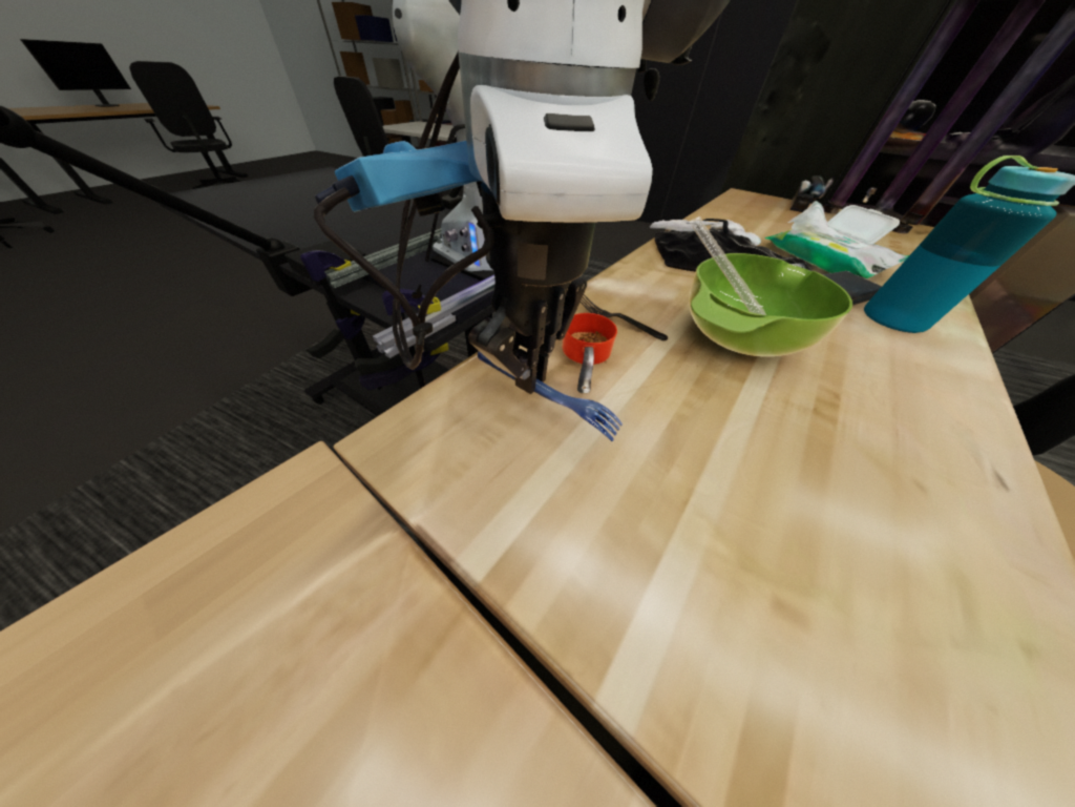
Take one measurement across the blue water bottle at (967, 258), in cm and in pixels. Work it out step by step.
Real size ≈ 9.9 cm
Endpoints: (937, 224), (985, 278)
Apparent size = √((985 - 937)² + (278 - 224)²) = 72 px
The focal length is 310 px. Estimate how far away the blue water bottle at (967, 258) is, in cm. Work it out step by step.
Distance = focal length · real size / apparent size = 310 · 9.9 / 72 = 42.6 cm
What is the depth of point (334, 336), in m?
0.642
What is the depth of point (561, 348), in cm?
44.9
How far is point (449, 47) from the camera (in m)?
0.443
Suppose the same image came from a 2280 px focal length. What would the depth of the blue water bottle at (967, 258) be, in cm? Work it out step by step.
Distance = focal length · real size / apparent size = 2280 · 9.9 / 72 = 313.5 cm
